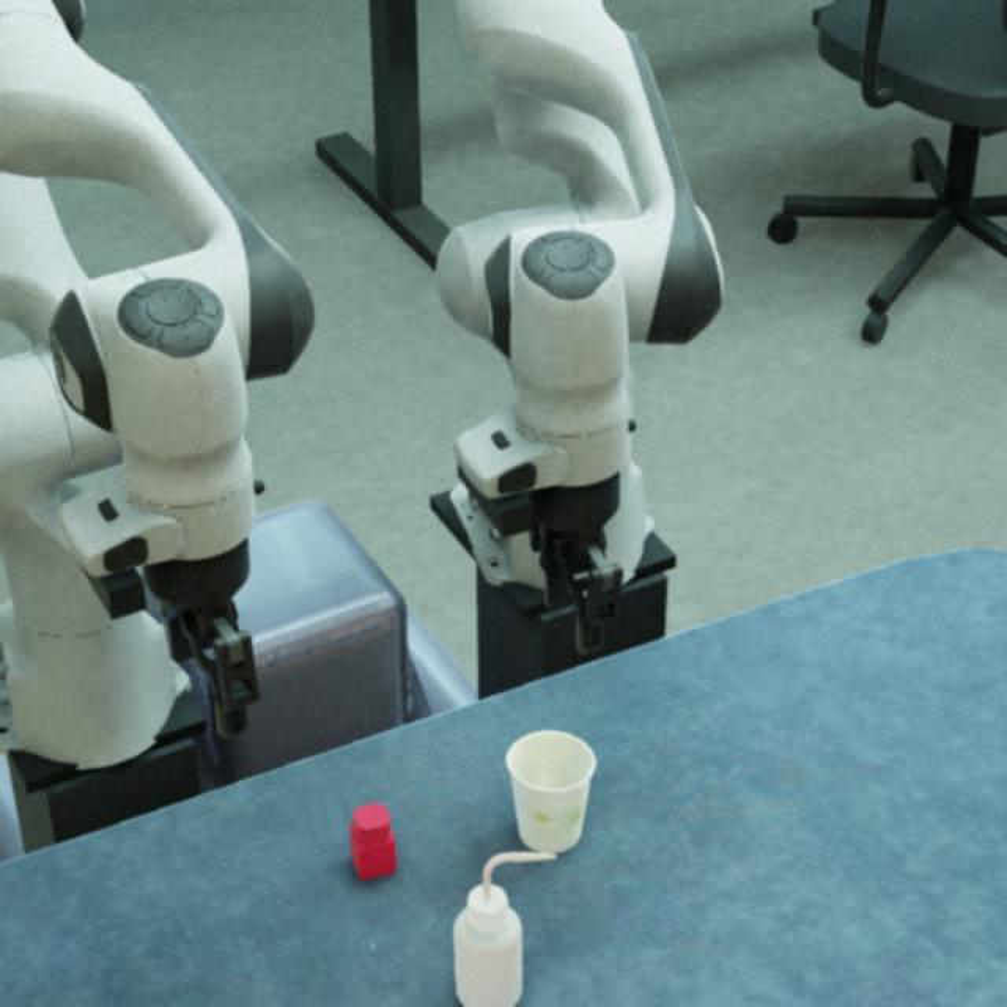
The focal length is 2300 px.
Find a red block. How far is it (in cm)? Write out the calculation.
Pixel: (367, 859)
Edges: (363, 805), (379, 876)
Apparent span = sqrt((379 - 363)^2 + (876 - 805)^2) = 73 px
Physical span: about 6.4 cm
Depth = focal length * physical span / apparent span = 2300 * 6.4 / 73 = 201.6 cm
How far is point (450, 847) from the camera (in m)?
1.970
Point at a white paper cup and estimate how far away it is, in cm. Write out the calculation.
Pixel: (542, 817)
Edges: (551, 732), (551, 852)
Apparent span = 852 - 732 = 120 px
Physical span: about 10.2 cm
Depth = focal length * physical span / apparent span = 2300 * 10.2 / 120 = 195.5 cm
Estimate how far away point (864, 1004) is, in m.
1.831
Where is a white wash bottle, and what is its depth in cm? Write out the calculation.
Pixel: (493, 973)
Edges: (455, 956), (521, 956)
Apparent span = 521 - 455 = 66 px
Physical span: about 5.2 cm
Depth = focal length * physical span / apparent span = 2300 * 5.2 / 66 = 181.2 cm
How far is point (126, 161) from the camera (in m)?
1.664
